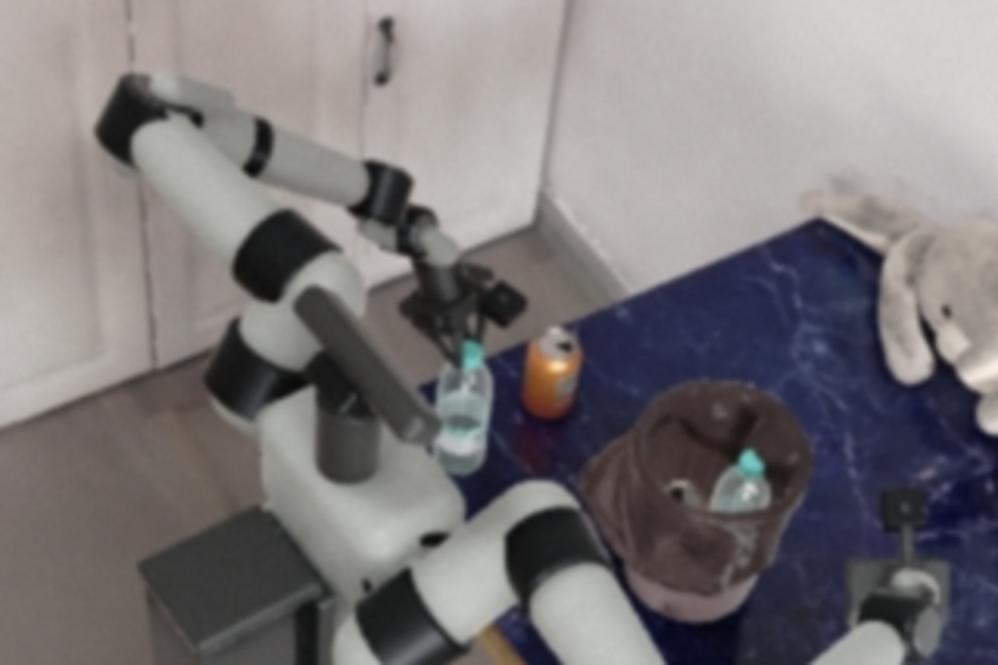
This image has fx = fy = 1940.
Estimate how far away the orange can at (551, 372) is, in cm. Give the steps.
Actual size ≈ 11.9 cm
Edges: (544, 418), (558, 327)
Size in the image = √((558 - 544)² + (418 - 327)²) = 92 px
Distance = focal length × actual size / size in the image = 1940 × 11.9 / 92 = 250.9 cm
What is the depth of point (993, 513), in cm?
251.4
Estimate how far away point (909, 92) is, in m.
2.719
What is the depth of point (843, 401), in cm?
258.4
